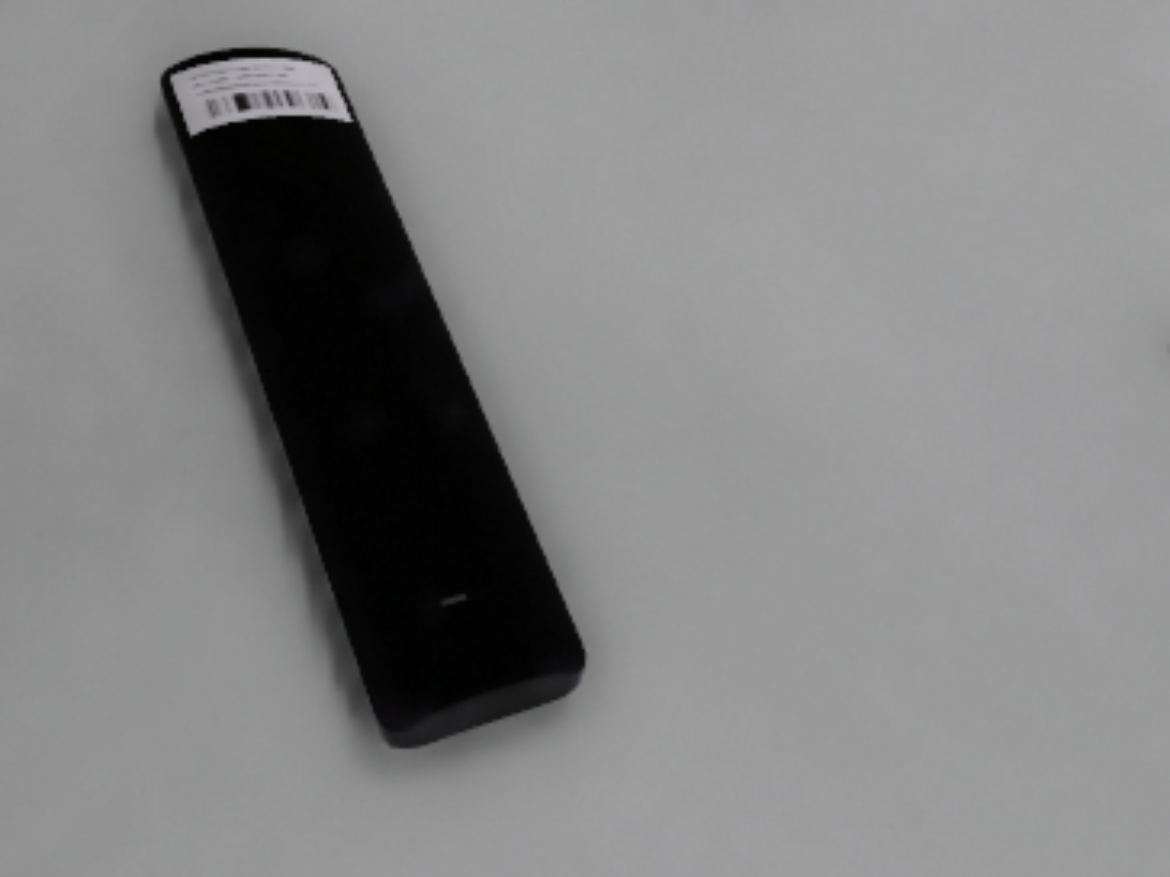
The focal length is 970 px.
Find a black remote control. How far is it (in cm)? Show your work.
Pixel: (470, 566)
Endpoints: (270, 414), (455, 350)
Apparent size = sqrt((455 - 270)**2 + (414 - 350)**2) = 196 px
Physical size ~ 3.5 cm
Distance = focal length * physical size / apparent size = 970 * 3.5 / 196 = 17.3 cm
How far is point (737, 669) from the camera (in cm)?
17.8
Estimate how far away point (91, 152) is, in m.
0.193
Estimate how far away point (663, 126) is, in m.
0.241
